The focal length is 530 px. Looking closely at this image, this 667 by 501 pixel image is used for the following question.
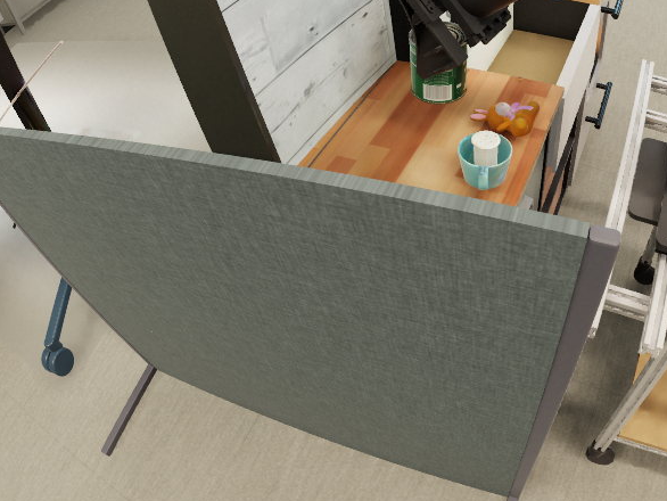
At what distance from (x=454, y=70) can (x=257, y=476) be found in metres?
0.79

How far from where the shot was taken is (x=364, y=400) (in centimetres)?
65.7

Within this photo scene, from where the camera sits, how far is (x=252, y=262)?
0.47 meters

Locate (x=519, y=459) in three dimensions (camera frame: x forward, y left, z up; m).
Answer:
(0.614, -0.235, -0.272)

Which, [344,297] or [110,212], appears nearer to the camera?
[344,297]

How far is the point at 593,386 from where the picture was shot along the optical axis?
89.1cm

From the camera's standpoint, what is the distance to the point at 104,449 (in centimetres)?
102.0

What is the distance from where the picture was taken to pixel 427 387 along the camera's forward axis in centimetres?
53.6

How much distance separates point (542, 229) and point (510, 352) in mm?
158

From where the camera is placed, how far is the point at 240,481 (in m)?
0.94

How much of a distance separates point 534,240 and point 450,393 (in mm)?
280

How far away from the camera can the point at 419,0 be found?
1.513ft

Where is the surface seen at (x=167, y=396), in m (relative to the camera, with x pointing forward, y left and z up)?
(1.089, 0.369, -0.313)

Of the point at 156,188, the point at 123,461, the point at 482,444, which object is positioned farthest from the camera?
the point at 123,461

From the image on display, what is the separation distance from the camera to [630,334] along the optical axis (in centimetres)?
93.5

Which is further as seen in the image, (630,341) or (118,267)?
(630,341)

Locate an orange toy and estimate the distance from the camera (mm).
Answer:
(523, 124), 554 mm

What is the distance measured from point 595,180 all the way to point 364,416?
0.89 metres
